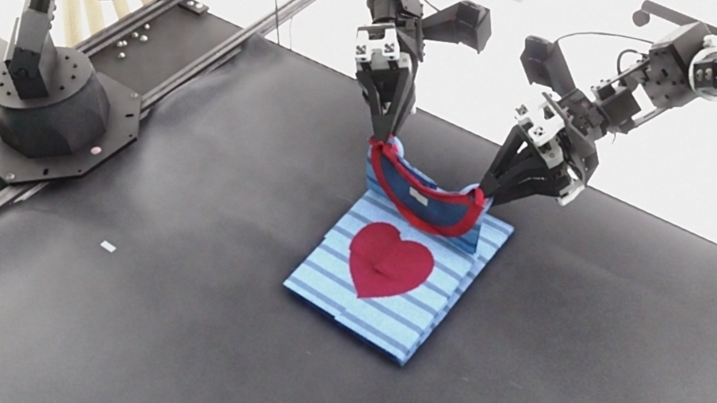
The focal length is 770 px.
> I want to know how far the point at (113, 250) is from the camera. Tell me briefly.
The point at (113, 250) sits about 88.0 cm away.
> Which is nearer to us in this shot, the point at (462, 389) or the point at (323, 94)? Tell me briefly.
I'd say the point at (462, 389).
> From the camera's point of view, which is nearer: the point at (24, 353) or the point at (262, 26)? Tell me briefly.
It looks like the point at (24, 353) is nearer.
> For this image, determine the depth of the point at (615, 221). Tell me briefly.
It's roughly 89.6 cm from the lens.
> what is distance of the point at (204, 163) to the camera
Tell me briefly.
The point at (204, 163) sits about 98.1 cm away.
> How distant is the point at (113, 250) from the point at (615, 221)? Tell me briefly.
Best guess: 57.8 cm.
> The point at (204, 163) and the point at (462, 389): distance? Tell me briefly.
Roughly 44.2 cm.
